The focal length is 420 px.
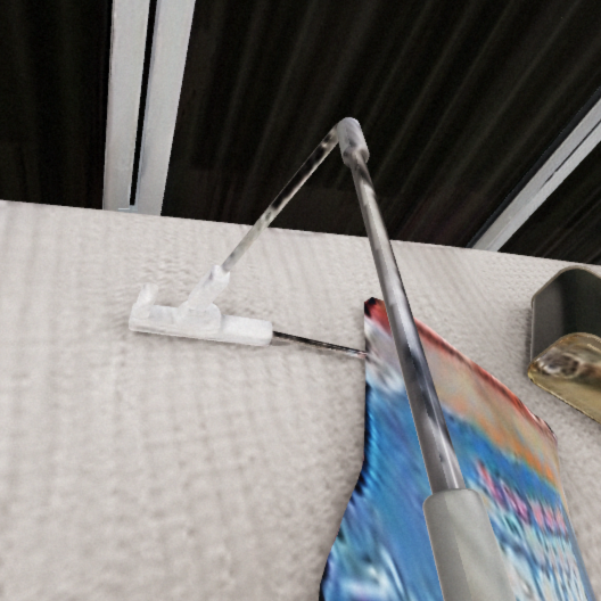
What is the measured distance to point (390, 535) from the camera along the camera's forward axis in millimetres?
176

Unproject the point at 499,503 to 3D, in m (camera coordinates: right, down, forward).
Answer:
(0.087, 0.088, 0.189)

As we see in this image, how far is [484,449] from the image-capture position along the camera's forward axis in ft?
0.687

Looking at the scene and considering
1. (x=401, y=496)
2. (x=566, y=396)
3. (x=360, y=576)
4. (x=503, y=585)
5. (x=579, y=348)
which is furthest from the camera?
(x=566, y=396)

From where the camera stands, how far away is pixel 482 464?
0.201 m

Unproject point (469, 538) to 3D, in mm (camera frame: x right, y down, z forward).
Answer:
(20, 28, 51)

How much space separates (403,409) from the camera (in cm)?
22.0

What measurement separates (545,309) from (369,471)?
0.646 feet

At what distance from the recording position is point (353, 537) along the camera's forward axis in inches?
6.85

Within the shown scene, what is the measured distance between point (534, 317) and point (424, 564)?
21.5 centimetres

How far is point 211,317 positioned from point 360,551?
0.117 meters

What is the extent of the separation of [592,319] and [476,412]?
0.110 m

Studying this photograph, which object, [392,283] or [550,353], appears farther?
[550,353]

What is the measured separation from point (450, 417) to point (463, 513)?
17.7cm

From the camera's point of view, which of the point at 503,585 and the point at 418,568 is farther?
the point at 418,568

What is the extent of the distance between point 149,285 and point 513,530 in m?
0.191

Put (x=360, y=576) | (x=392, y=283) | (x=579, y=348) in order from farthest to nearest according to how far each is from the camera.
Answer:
(x=579, y=348)
(x=360, y=576)
(x=392, y=283)

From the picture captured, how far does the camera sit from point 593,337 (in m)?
0.247

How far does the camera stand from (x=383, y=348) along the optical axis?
0.247m

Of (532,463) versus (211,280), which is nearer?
(211,280)

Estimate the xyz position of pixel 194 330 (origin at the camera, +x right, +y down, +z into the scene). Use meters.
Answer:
(-0.053, 0.014, 0.216)

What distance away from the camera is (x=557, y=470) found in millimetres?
233

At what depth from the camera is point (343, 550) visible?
0.559 feet
